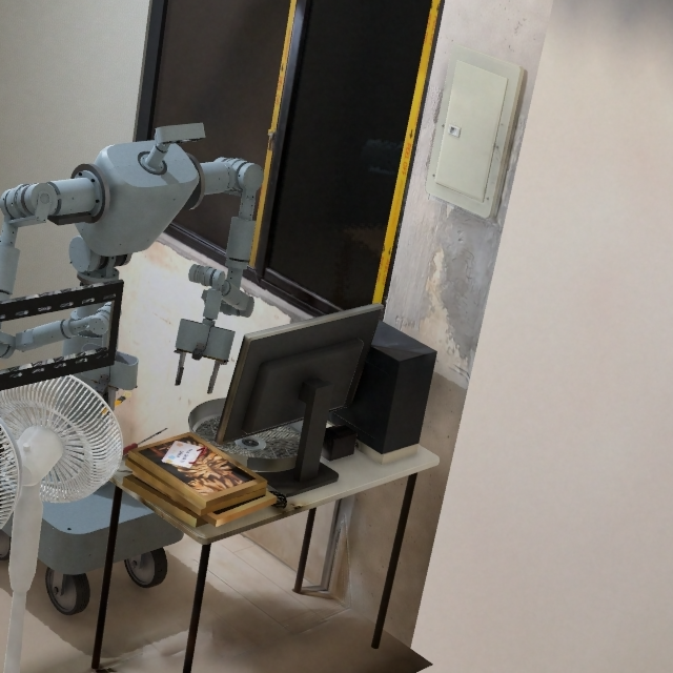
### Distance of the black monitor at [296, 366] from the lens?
4.29 m.

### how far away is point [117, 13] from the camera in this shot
5.51 m.

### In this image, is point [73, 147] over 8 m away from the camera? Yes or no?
No.

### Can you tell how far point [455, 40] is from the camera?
4.46 m.

